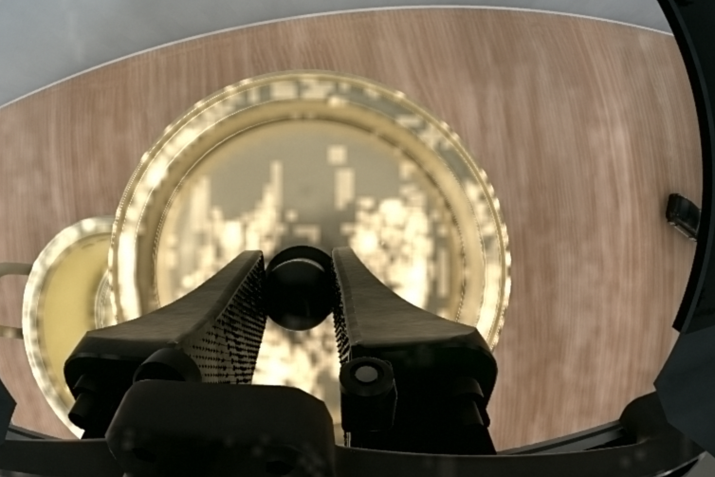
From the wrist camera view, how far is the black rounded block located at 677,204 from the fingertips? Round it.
0.33 meters

